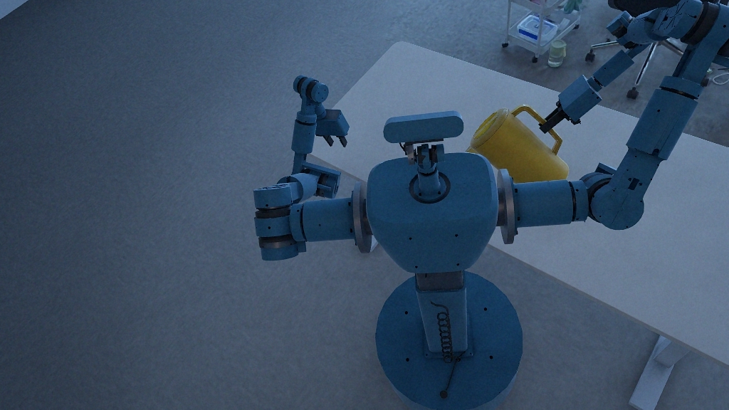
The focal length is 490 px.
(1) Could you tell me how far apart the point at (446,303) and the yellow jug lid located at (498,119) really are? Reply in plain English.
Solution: The Euclidean distance from the point at (446,303) to the yellow jug lid located at (498,119) measures 1.8 feet.
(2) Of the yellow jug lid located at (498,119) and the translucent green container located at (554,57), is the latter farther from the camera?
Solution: Yep
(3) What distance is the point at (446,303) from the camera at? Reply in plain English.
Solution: The point at (446,303) lies at roughly 4.8 feet from the camera.
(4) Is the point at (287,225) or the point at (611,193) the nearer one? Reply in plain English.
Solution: Measured from the camera, the closer of the point at (287,225) and the point at (611,193) is the point at (611,193).
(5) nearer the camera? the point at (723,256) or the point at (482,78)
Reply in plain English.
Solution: Of the point at (723,256) and the point at (482,78), nearest the camera position is the point at (723,256).
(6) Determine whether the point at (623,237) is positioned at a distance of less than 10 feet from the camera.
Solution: Yep
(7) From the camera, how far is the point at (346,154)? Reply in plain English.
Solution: The camera is separated from the point at (346,154) by 6.1 feet.
